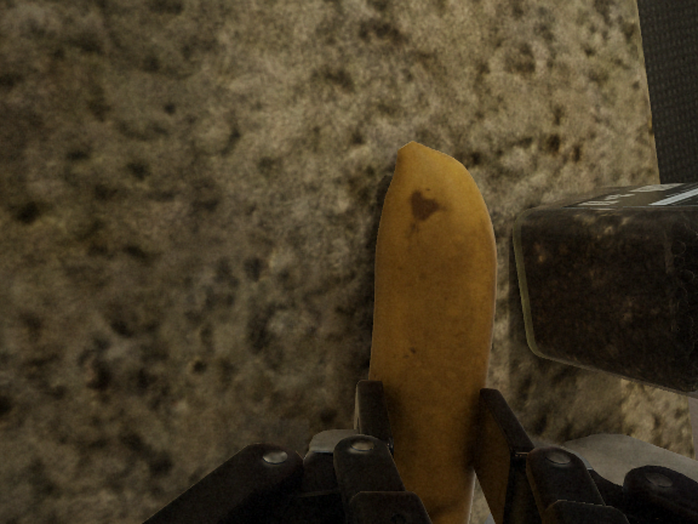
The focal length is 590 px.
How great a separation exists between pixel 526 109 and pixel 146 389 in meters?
0.158

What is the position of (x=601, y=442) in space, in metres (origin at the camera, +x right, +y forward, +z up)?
(0.098, 0.233, -0.070)

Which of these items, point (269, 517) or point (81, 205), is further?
point (81, 205)

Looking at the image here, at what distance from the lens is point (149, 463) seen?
0.154 metres

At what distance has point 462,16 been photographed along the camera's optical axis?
19.6cm

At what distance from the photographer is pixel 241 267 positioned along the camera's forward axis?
0.163m

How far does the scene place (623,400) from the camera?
25.0 centimetres

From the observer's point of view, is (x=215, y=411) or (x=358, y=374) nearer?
(x=215, y=411)

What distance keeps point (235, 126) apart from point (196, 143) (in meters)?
0.012

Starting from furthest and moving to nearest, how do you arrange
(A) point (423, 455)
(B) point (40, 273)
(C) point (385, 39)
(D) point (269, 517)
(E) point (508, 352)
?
(E) point (508, 352) → (C) point (385, 39) → (A) point (423, 455) → (B) point (40, 273) → (D) point (269, 517)

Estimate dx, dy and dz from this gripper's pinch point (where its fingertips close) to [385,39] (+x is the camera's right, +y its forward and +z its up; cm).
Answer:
(-1.0, 1.1, 11.2)

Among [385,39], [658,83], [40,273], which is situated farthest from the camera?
[658,83]

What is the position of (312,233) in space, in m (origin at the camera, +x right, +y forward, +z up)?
(-0.011, 0.174, 0.008)

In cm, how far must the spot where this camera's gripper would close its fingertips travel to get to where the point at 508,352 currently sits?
5.9

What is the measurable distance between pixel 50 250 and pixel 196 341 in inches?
1.72

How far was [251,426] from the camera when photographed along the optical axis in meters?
0.168

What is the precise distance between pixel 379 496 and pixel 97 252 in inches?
3.61

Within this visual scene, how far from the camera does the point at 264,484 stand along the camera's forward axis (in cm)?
10.8

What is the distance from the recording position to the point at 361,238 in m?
0.182

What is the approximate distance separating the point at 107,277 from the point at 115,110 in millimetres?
42

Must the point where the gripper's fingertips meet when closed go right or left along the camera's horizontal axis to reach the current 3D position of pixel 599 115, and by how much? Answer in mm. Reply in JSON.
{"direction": "right", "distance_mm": 75}

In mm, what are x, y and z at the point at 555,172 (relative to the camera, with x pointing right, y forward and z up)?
(77, 222, 33)

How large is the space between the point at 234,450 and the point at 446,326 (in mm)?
69

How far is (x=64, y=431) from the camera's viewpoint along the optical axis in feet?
0.470

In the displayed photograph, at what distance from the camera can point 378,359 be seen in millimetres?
172

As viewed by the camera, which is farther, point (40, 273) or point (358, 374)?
point (358, 374)

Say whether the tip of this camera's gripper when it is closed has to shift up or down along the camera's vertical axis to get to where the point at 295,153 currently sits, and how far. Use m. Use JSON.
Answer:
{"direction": "up", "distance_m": 0.075}
